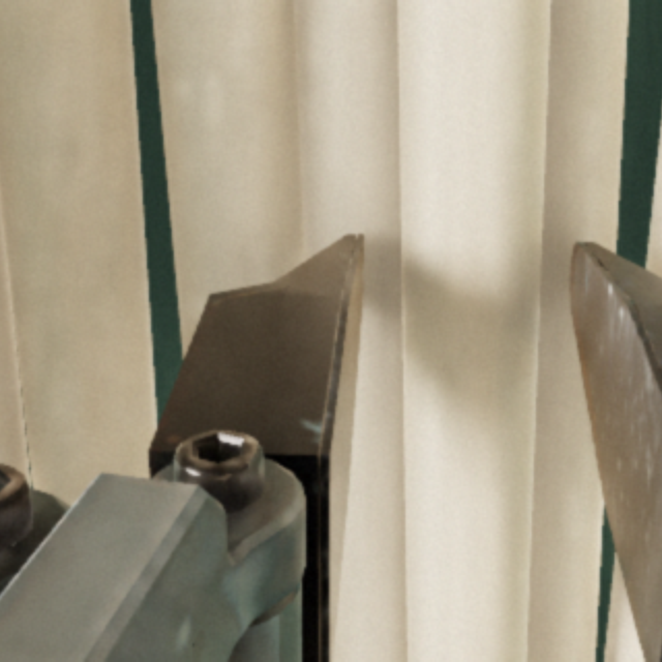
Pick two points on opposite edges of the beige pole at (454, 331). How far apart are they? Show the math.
Actual size ≈ 1.5 cm
Edges: (403, 331), (537, 331)
Apparent size = 537 − 403 = 134 px
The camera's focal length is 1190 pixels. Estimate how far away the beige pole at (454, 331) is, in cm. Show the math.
Distance = focal length × actual size ÷ apparent size = 1190 × 1.5 ÷ 134 = 13.3 cm
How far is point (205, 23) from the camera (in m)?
0.124
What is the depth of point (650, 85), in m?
0.150
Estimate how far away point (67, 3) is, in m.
0.122
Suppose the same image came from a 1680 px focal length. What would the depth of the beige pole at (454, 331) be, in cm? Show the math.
Distance = focal length × actual size ÷ apparent size = 1680 × 1.5 ÷ 134 = 18.8 cm
